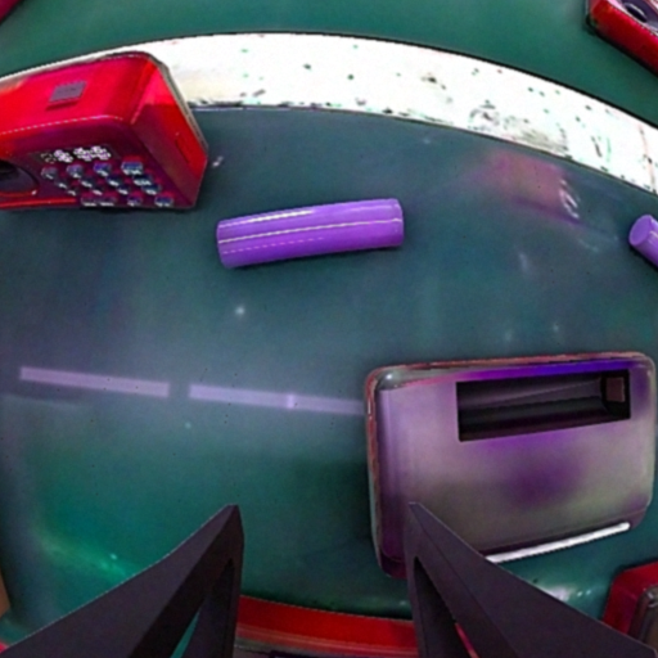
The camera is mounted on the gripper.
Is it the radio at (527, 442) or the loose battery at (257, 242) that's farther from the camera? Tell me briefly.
The loose battery is farther.
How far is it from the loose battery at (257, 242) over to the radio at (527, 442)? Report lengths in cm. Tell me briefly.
11 centimetres or so.
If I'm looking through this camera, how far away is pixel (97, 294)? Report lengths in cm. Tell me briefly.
Estimated at 15 centimetres.
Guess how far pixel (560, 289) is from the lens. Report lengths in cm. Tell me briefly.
Maybe 16 centimetres.
